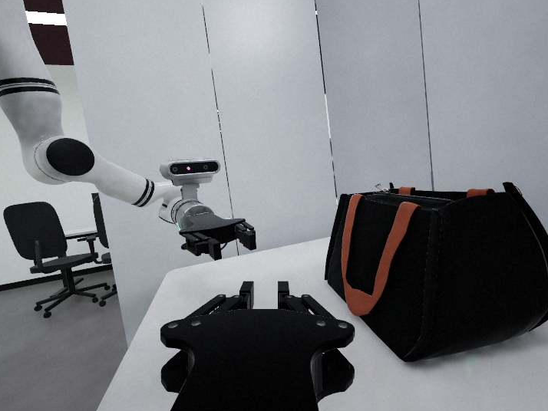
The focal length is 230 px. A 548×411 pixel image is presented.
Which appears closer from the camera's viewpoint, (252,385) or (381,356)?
(252,385)

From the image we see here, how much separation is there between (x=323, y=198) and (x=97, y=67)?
33.55 inches

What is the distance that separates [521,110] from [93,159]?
687mm

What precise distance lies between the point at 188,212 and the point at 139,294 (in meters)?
0.587

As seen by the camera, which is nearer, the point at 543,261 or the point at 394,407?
the point at 394,407

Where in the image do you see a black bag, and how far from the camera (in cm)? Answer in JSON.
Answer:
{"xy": [477, 243], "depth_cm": 25.1}

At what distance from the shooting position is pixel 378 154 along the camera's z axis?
0.660m

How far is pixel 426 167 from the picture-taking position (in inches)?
20.79

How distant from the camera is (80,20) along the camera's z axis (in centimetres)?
72.3

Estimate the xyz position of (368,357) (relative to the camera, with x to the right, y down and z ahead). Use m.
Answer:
(0.106, 0.172, 0.262)

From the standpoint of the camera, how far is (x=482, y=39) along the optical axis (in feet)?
1.304

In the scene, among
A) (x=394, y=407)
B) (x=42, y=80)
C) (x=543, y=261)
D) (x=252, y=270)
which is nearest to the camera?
(x=394, y=407)

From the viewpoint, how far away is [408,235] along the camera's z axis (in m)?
0.279

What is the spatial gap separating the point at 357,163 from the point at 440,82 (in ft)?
1.029

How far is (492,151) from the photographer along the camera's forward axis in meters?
0.408

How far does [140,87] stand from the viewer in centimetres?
76.2

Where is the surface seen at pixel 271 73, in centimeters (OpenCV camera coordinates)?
(-0.8, -46.7, 83.3)

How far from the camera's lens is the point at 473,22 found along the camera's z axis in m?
0.406
